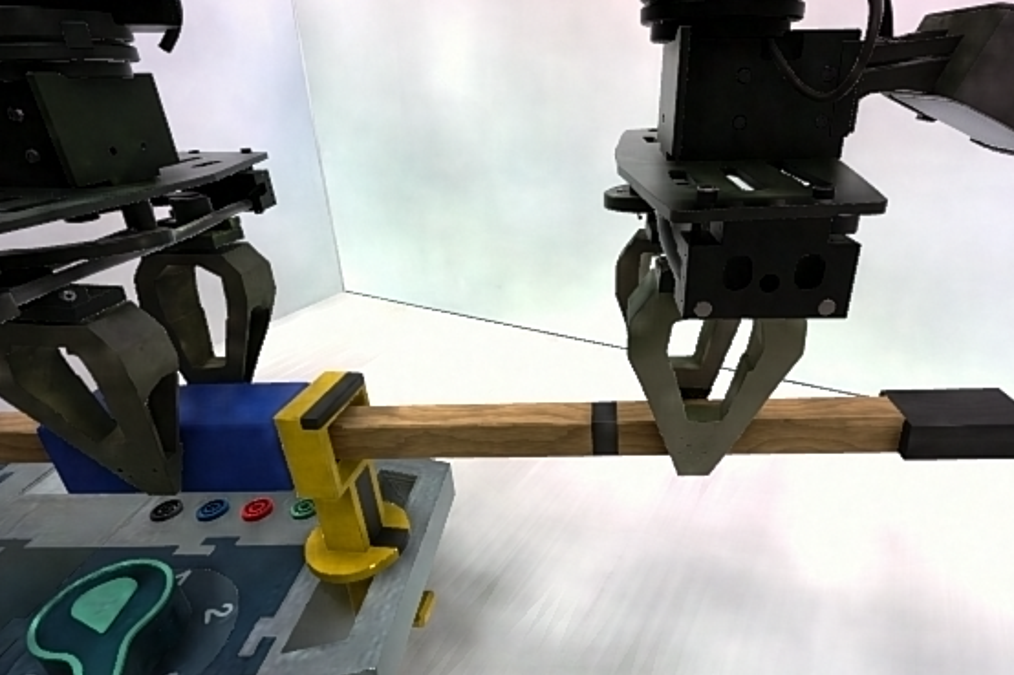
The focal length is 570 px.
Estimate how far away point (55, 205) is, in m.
0.16
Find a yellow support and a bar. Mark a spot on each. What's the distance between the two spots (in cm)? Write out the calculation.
Yellow support: at (374, 524), depth ≈ 24.9 cm
Bar: at (921, 427), depth ≈ 20.3 cm
Difference across the image ≈ 21.7 cm
Depth difference = 24.9 - 20.3 = 4.6 cm
Distance = √(difference across the image² + depth difference²) = √(21.7² + 4.6²) = 22.2 cm
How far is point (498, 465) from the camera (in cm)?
44.6
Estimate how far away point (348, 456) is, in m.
0.23
